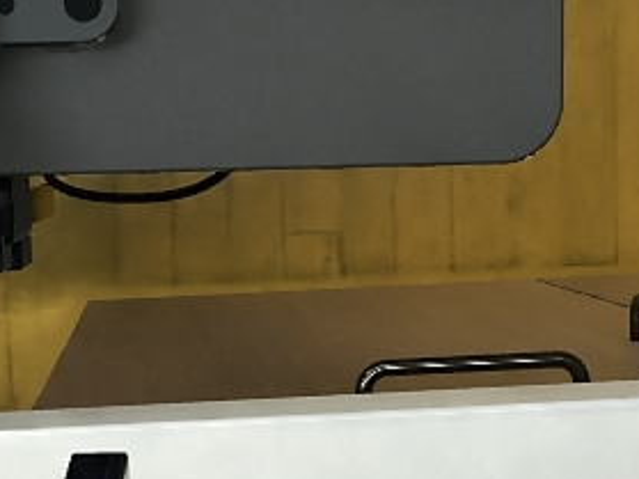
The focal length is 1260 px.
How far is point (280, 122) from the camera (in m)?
0.429
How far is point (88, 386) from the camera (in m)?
0.738
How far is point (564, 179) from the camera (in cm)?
132.1
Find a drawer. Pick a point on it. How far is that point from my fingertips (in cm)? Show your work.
Where the fingertips would meet: at (450, 474), depth ≈ 17.2 cm
Drawer: at (525, 363), depth ≈ 58.0 cm
Forward = object depth - fingertip depth = 58.0 - 17.2 = 40.8 cm
Right of the fingertips ≈ 11.6 cm
Down from the fingertips ≈ 0.2 cm
Distance = sqrt(forward^2 + right^2 + down^2) = sqrt(40.8^2 + 11.6^2 + 0.2^2) = 42.4 cm
